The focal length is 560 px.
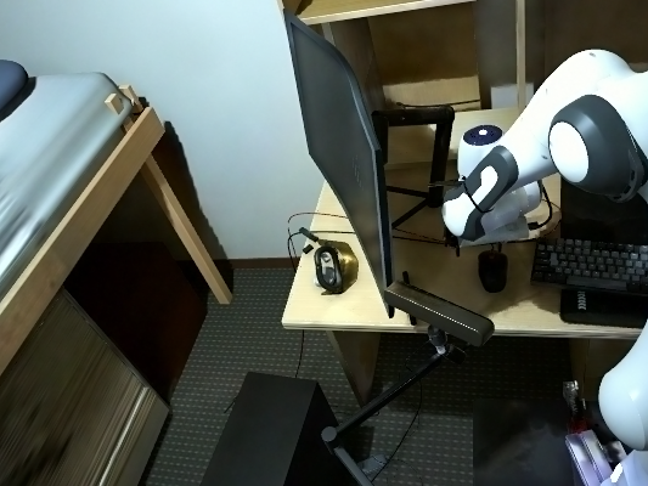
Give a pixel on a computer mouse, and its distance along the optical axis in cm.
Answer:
(494, 282), 127.0 cm

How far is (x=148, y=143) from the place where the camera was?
193.8 centimetres

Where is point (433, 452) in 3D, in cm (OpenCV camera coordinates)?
(35.9, 68.6, 182.8)

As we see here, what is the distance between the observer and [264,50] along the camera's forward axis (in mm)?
1810

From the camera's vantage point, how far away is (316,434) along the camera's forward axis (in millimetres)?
1585

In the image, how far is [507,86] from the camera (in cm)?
174.1

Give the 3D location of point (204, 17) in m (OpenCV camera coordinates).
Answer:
(-0.374, -0.709, 1.766)

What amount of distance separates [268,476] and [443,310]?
84.7 centimetres

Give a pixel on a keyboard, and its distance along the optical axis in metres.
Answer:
(602, 273), 1.205 metres

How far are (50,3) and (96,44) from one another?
0.578 ft

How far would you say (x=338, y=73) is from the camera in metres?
1.140

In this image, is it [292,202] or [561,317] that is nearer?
[561,317]

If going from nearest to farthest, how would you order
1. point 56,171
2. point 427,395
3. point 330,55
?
point 330,55 < point 56,171 < point 427,395

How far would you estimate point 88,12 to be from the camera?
1833mm

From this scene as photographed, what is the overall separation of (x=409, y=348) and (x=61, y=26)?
1666mm

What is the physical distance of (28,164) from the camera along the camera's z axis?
5.052 feet

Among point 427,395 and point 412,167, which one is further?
point 427,395

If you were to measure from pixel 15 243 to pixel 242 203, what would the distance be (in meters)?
1.019

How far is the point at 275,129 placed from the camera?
6.674ft
